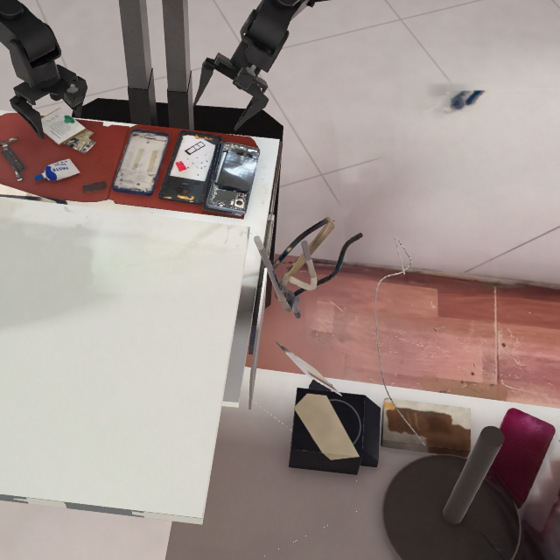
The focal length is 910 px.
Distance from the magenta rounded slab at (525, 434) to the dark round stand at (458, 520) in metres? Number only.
0.23
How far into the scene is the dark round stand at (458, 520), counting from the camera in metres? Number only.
1.59
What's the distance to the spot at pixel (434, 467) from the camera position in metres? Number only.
1.67
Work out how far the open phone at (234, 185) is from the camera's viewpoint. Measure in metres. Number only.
1.68
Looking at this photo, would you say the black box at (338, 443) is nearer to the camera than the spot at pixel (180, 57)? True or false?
true
